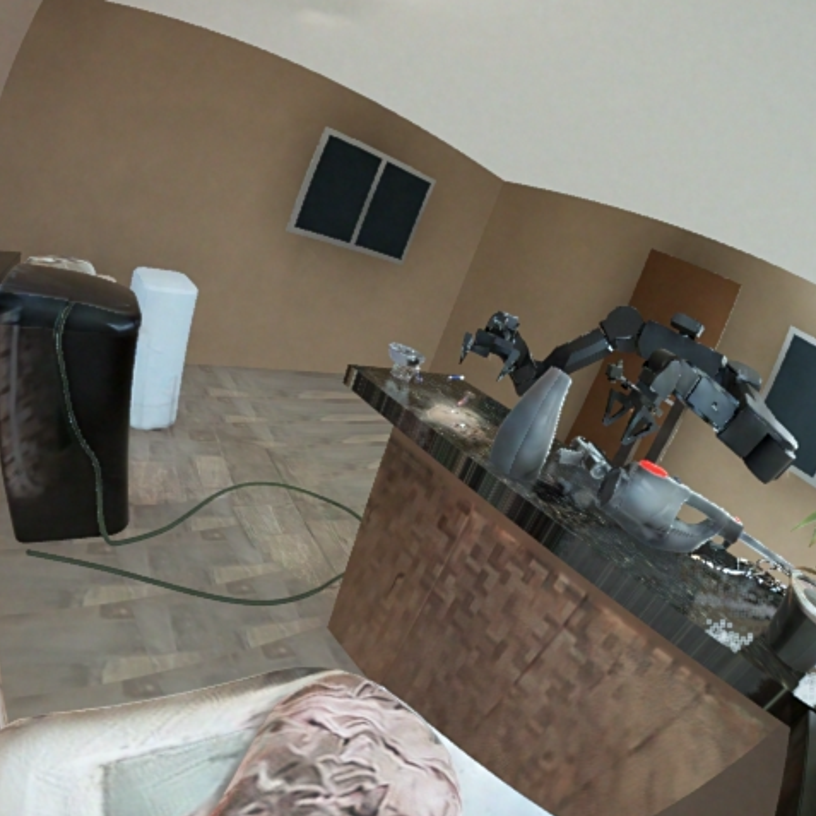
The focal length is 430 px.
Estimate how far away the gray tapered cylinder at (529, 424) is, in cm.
74.2
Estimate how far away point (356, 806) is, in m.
0.235
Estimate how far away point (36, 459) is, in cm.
91.3
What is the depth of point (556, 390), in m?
0.716
